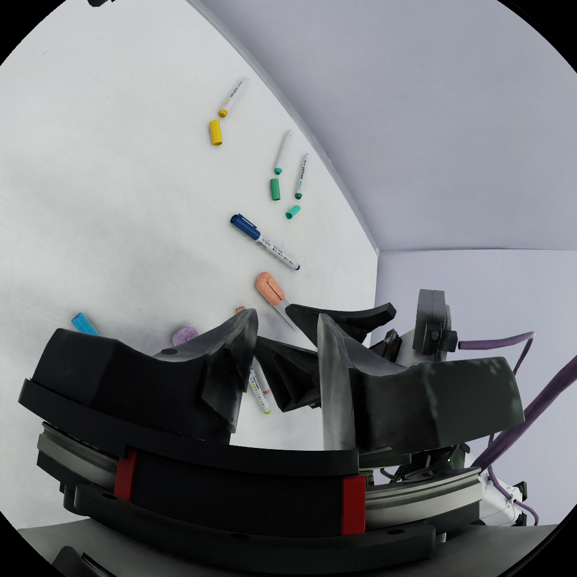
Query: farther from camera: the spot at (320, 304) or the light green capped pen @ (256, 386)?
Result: the spot at (320, 304)
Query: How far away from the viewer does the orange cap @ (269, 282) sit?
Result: 306 millimetres
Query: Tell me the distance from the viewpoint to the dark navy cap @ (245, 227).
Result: 283 millimetres
